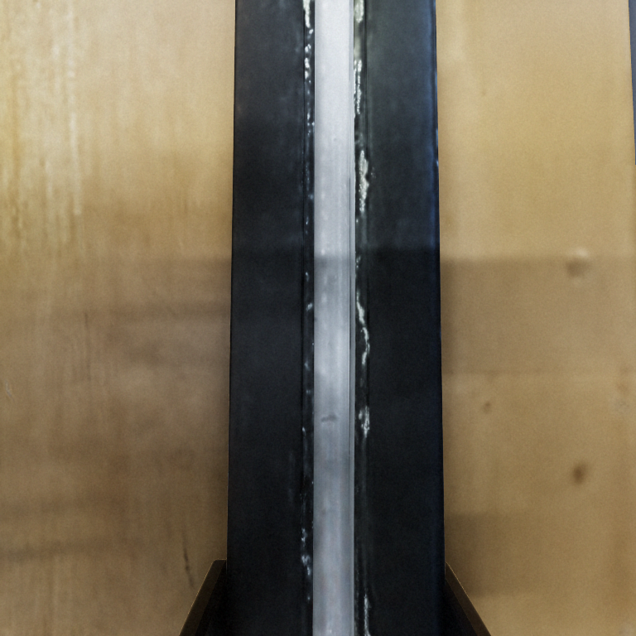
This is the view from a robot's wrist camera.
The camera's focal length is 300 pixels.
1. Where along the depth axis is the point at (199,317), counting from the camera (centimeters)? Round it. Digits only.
12
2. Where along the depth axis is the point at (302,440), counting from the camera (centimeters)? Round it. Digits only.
10
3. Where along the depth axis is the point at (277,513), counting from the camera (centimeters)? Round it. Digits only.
9
